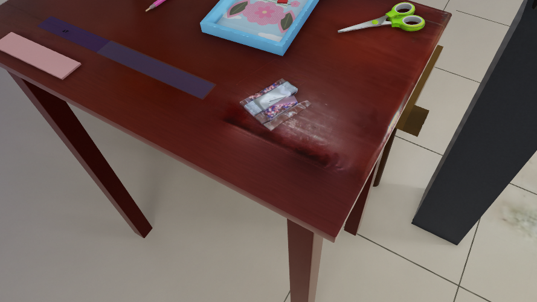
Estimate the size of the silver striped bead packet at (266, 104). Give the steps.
True span ≈ 7.3 cm
Endpoints: (250, 114), (296, 88)
Span in the image = √((296 - 250)² + (114 - 88)²) = 53 px
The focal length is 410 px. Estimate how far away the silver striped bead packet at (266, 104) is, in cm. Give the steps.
Depth = focal length × true span / span in the image = 410 × 7.3 / 53 = 56.5 cm
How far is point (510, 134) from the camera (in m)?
0.809
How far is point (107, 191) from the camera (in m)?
1.006
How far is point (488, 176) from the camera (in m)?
0.925
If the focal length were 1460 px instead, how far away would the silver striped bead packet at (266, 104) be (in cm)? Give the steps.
Depth = focal length × true span / span in the image = 1460 × 7.3 / 53 = 201.1 cm
